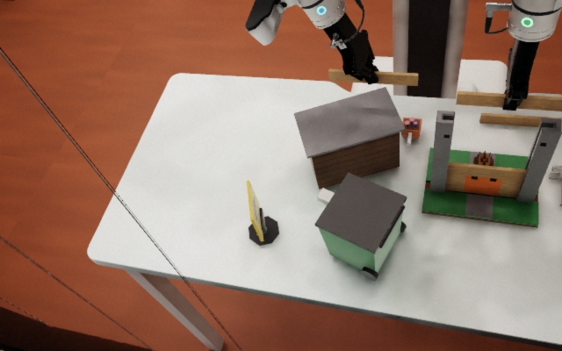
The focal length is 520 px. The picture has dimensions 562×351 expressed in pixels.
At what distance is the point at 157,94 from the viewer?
2.32 meters

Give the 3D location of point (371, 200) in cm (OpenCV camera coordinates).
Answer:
(14.4, 4.0, 82.7)

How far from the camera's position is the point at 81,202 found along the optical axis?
2053mm

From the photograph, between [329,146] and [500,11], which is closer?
[329,146]

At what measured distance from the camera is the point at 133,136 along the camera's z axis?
2.20m

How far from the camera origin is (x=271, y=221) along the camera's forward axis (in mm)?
972

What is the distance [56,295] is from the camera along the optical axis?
1838 mm

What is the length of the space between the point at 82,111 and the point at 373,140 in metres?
1.80

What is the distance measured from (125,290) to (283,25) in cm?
137.2

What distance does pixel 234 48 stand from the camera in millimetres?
2388

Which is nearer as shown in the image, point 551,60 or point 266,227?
point 266,227

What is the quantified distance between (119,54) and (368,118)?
191.9 cm

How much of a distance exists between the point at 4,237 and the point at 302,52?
1440 millimetres

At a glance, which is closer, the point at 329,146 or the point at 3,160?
the point at 329,146

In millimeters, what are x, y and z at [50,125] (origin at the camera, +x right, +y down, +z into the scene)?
(-1038, -223, 2332)

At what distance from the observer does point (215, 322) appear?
1672 mm

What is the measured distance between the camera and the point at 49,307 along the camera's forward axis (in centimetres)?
181.6
